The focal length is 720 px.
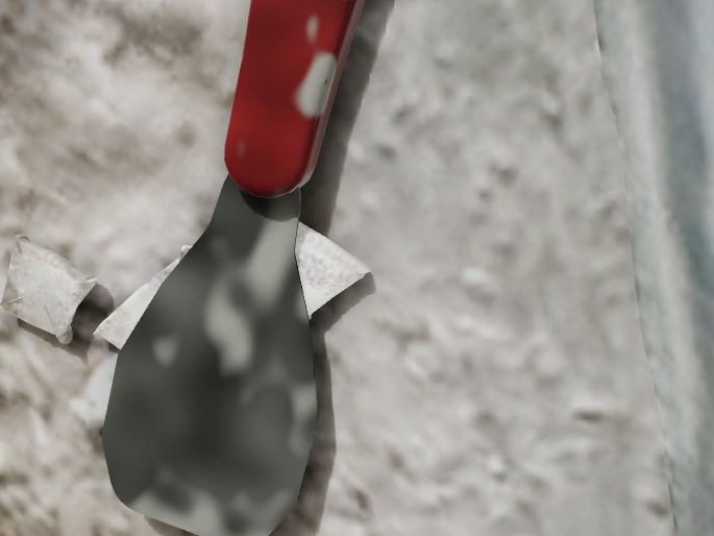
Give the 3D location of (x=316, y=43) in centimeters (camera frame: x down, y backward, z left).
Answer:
(-4.4, -14.1, 0.8)

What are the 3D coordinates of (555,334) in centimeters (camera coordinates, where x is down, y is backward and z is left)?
(1.4, -15.8, -4.3)

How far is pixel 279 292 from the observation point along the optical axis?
0.158 m

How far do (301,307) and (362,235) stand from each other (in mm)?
21

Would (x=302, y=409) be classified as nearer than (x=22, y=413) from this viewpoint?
Yes

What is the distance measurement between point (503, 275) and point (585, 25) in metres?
0.054

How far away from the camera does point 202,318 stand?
0.533 ft

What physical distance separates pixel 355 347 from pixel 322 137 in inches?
1.91

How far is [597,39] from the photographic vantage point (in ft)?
0.475

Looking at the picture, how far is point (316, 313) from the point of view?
16.7 centimetres

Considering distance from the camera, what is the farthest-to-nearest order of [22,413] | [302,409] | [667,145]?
[22,413] > [302,409] > [667,145]

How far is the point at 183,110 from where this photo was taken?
6.46 inches

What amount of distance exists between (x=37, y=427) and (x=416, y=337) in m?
0.102

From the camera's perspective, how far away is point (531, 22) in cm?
14.6

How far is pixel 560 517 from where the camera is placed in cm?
16.5

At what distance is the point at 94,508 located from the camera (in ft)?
0.615
